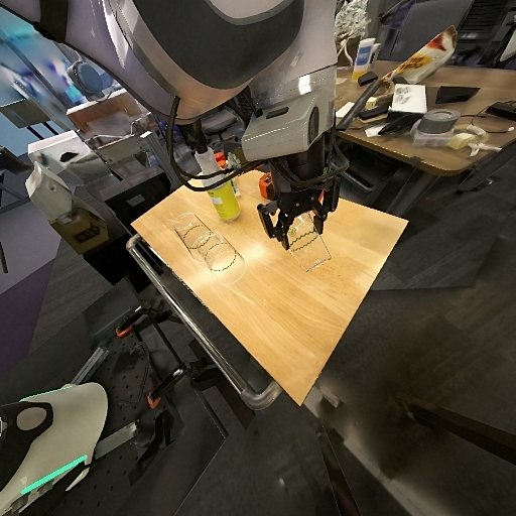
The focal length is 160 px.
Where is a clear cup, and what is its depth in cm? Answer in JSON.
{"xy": [212, 243], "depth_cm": 30.1}
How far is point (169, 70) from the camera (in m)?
0.101
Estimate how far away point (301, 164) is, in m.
0.189
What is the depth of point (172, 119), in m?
0.133
